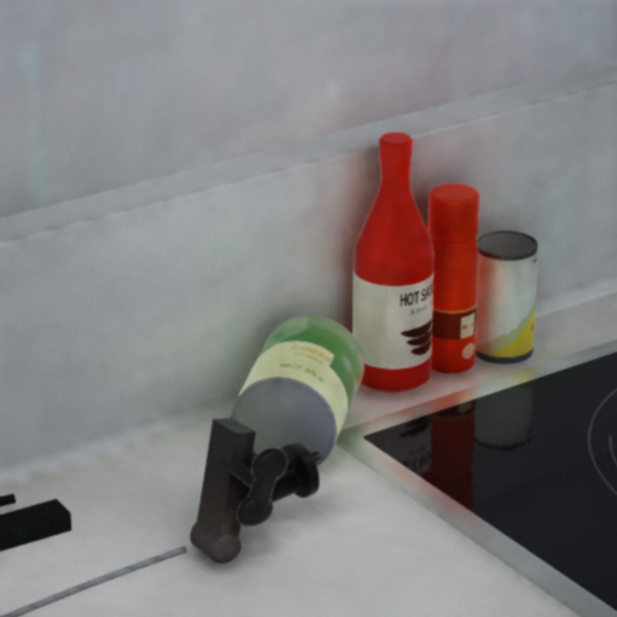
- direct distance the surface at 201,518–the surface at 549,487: 138 millimetres
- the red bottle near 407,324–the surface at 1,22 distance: 214 millimetres
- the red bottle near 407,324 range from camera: 1005 millimetres
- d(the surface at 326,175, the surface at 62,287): 124 millimetres
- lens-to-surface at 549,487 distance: 941 millimetres
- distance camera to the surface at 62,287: 939 millimetres
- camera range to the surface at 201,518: 902 millimetres
